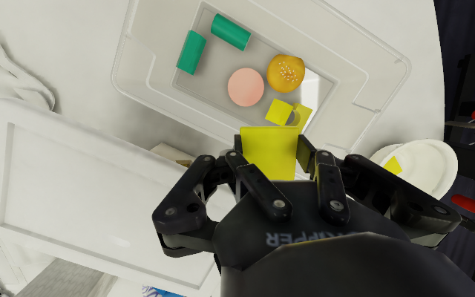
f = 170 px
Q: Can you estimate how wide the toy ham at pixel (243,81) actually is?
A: 65 millimeters
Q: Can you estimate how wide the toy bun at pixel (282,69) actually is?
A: 67 millimeters
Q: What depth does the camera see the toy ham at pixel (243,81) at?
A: 303 millimeters
